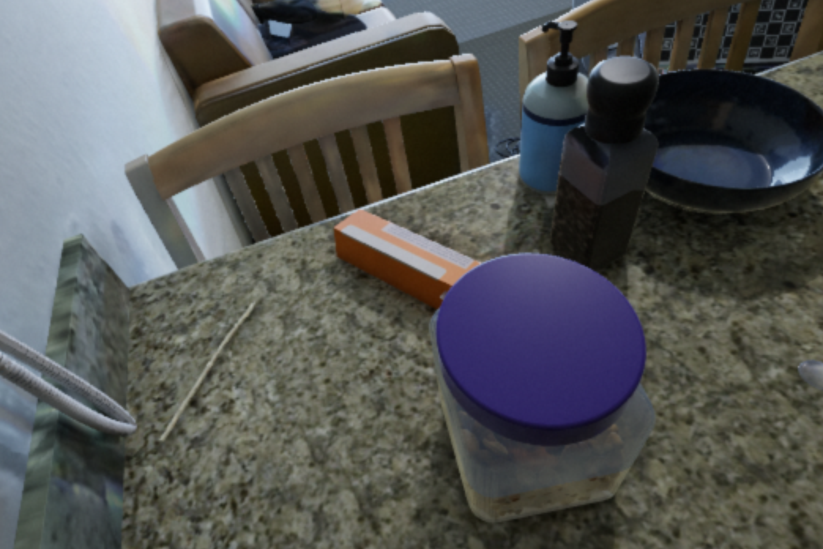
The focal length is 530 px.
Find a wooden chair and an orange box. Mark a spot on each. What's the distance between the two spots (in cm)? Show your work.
Wooden chair: at (216, 149), depth ≈ 68.7 cm
Orange box: at (405, 253), depth ≈ 52.2 cm
Gap across the image ≈ 25.7 cm
Depth gap = 68.7 - 52.2 = 16.5 cm
Distance = √(gap across the image² + depth gap²) = √(25.7² + 16.5²) = 30.5 cm
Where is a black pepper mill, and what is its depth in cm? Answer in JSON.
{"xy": [590, 205], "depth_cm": 44.8}
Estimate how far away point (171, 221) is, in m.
0.70
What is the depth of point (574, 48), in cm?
70.0
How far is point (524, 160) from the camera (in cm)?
57.4
